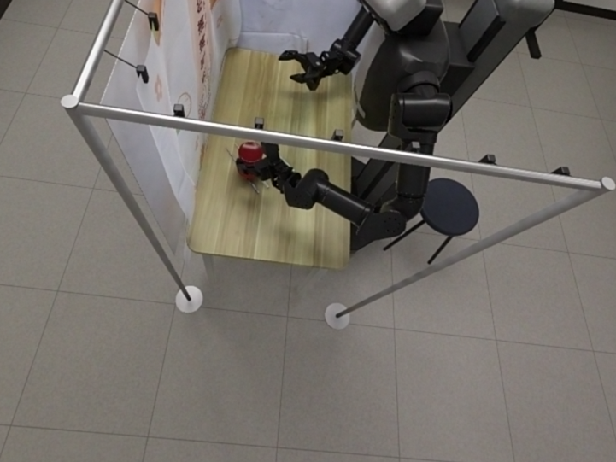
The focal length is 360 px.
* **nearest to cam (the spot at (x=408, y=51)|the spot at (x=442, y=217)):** the spot at (x=408, y=51)
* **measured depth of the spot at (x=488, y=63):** 1.00 m
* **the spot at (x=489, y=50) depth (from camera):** 0.96 m
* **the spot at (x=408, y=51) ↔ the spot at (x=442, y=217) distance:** 1.07 m
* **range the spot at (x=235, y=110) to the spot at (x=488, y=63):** 0.94 m
